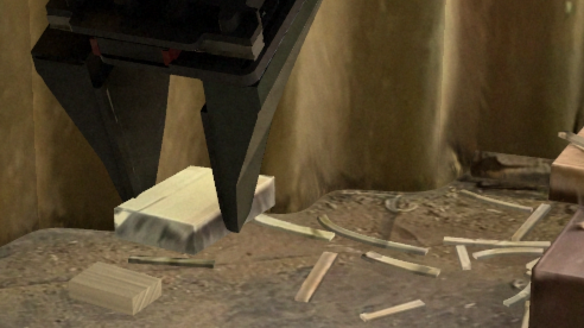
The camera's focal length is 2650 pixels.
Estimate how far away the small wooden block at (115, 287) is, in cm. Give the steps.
Actual size ≈ 3.9 cm
Edges: (75, 276), (155, 299)
Size in pixels = sqrt((155 - 75)^2 + (299 - 276)^2) = 83 px
Distance from the camera = focal length * actual size / size in pixels = 2650 * 3.9 / 83 = 124.5 cm
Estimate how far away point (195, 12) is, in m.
0.921
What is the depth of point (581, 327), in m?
1.033
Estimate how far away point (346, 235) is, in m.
1.301
